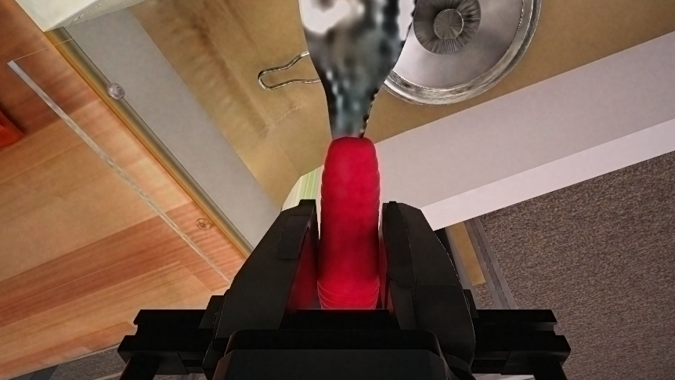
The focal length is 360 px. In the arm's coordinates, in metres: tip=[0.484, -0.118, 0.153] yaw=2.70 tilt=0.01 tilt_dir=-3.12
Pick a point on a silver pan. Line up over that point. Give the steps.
Silver pan: at (300, 81)
Going straight down, the gripper lands at: (352, 74)
Offset right in the picture ≈ -0.033 m
Offset up in the picture ≈ 0.004 m
Picture right, in the arm's axes = (cos(yaw), sin(yaw)) = (cos(2.70), sin(2.70)) = (-0.904, 0.427)
Picture up, in the arm's axes = (-sin(yaw), cos(yaw)) = (-0.427, -0.904)
Move = offset right · picture right + offset up · picture up = -0.033 · (-0.904, 0.427) + 0.004 · (-0.427, -0.904) = (0.028, -0.018) m
Target = tip + move = (0.484, -0.118) + (0.028, -0.018) = (0.512, -0.136) m
Distance to move = √(0.028² + (-0.018)²) = 0.033 m
Lined up already (within 0.02 m)? 0.033 ≥ 0.02, so no
